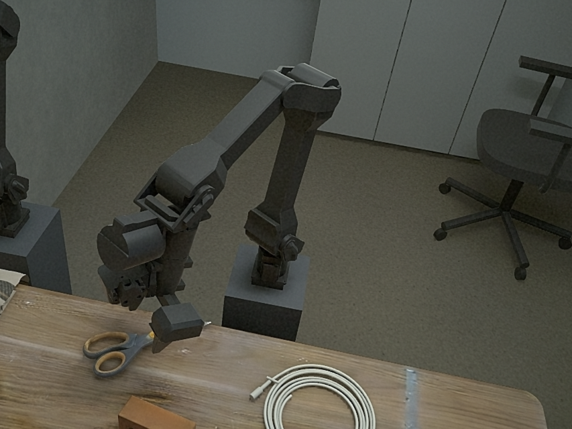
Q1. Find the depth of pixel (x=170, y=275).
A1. 78.7 centimetres.

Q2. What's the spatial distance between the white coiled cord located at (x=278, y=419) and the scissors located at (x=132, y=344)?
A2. 25.4 centimetres.

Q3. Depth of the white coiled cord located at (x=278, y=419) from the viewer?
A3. 86.2 centimetres.

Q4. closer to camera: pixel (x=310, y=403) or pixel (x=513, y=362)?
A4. Pixel (x=310, y=403).

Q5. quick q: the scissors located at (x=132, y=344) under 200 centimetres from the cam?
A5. Yes.

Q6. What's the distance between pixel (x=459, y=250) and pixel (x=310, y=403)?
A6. 182.5 centimetres.

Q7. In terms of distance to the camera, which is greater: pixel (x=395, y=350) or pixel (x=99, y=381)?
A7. Pixel (x=395, y=350).

